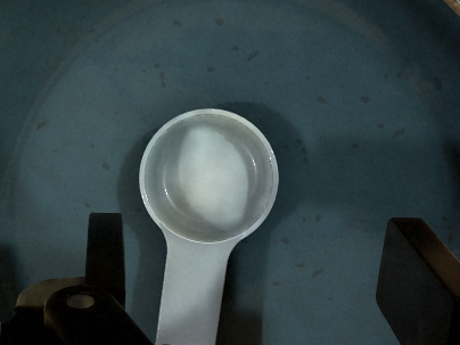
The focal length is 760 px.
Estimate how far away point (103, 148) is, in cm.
25.1
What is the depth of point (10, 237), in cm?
25.9
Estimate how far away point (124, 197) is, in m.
0.252
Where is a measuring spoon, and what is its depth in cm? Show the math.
Position in the image: (204, 199)
Opposite edges: (158, 319), (232, 112)
Span in pixels = √((232 − 158)² + (319 − 112)²) = 220 px
Physical span ≈ 6.7 cm
Depth = focal length × physical span ÷ span in pixels = 760 × 6.7 ÷ 220 = 23.1 cm
